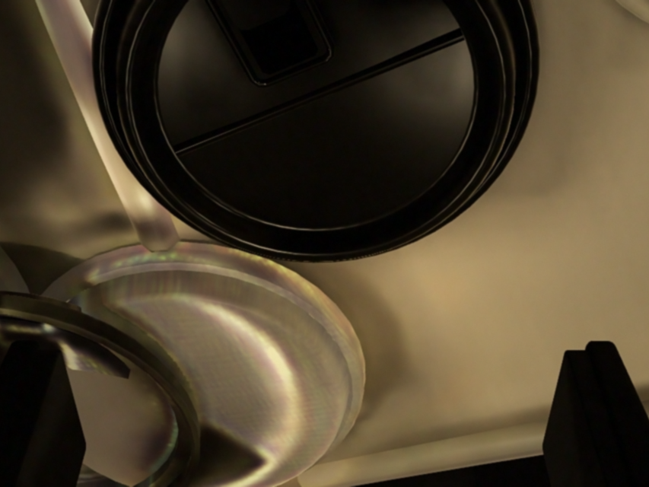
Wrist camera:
Of the spot at <179, 214> and the spot at <293, 49>, which is a longer way from the camera?
the spot at <179, 214>
Which is the more distant of the spot at <3, 483> and the spot at <259, 186>?
the spot at <259, 186>
Estimate how far from the lens the spot at <286, 348> is.
about 21.0 cm
Tell me the distance between the camera and the spot at <117, 11>.
about 16.6 cm
How distant is the spot at <117, 11> from the spot at <286, 348>?
about 8.8 cm
I want to know how far the spot at <188, 345> is from the camera.
about 20.9 cm
